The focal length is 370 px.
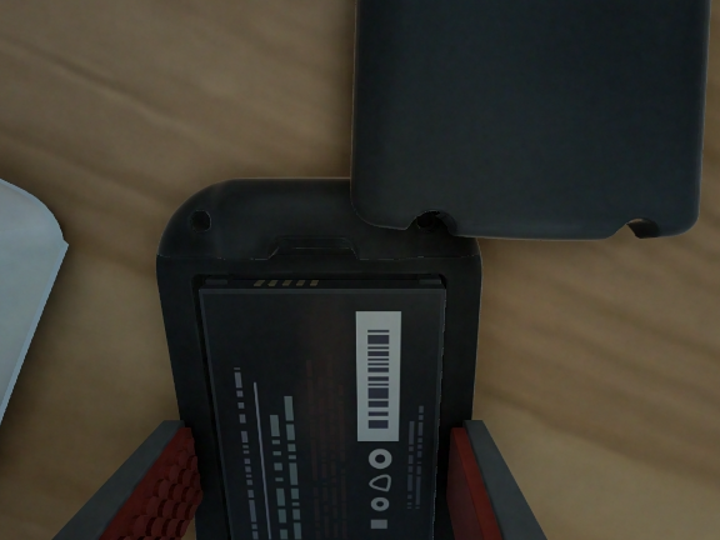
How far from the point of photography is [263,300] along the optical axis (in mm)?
79

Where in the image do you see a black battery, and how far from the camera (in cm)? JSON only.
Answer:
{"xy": [293, 431], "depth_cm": 8.7}

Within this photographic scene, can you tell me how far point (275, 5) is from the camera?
81 mm

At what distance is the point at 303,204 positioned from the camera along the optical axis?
7.0cm

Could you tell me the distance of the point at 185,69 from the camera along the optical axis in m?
0.085

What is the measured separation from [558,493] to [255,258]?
115mm

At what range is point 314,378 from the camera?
83mm

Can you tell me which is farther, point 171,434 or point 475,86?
point 171,434

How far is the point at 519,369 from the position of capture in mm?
101

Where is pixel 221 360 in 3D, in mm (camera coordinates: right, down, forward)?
(-30, 20, 83)

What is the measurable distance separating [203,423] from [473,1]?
103mm

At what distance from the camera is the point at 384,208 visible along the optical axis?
0.063 m

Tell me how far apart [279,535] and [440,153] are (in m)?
0.100

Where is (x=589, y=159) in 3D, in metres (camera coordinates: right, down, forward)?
(0.040, -0.019, 0.062)

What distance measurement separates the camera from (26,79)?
0.087 meters

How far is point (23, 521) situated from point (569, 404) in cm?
17.3

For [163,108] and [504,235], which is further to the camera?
[163,108]

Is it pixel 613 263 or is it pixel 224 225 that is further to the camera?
pixel 613 263
